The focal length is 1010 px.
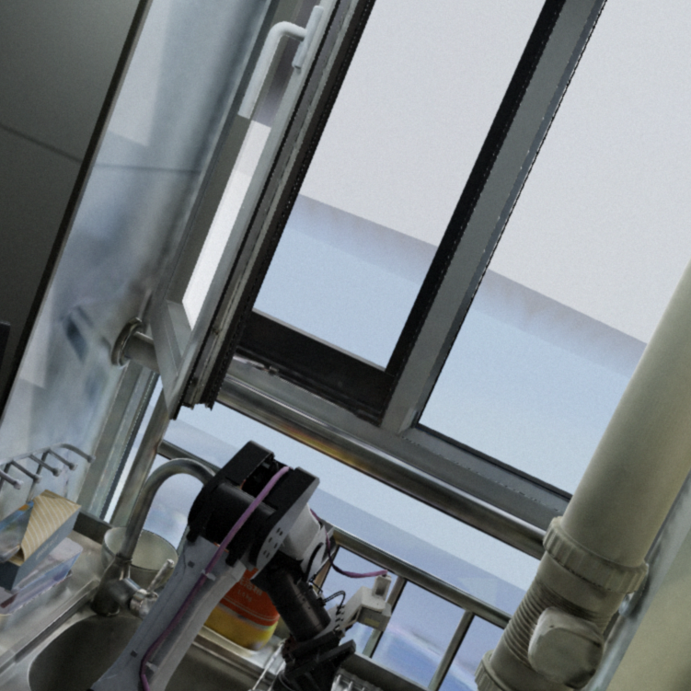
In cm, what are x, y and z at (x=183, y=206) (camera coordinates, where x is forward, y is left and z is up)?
(167.7, 27.1, 23.2)

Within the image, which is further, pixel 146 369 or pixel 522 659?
pixel 146 369

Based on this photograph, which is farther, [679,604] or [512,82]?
[512,82]

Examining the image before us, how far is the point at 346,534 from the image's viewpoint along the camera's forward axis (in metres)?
1.66

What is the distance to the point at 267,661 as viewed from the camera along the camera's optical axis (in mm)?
1551

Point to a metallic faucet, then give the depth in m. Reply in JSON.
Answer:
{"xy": [107, 598], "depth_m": 1.490}

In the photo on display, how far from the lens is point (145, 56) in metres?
1.30

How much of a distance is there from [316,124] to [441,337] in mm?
490

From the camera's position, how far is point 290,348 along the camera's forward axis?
1.74 metres

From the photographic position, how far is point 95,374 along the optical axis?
64.23 inches

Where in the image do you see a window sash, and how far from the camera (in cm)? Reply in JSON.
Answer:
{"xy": [238, 189], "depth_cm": 151.2}

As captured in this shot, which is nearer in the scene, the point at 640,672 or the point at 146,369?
the point at 640,672

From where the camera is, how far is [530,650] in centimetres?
133.1

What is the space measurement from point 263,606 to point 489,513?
37.6 centimetres

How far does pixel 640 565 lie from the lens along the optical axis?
1.36m

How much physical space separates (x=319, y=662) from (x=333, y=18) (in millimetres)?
820

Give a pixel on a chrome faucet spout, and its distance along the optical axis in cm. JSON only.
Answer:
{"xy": [141, 514], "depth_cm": 147.0}

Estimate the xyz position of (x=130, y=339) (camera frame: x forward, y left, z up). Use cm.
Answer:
(166.9, 35.8, 1.1)

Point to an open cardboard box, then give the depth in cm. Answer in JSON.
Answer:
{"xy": [5, 545], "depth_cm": 133.6}

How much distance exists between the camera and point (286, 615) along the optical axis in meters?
1.36

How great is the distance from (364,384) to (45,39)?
76.3cm
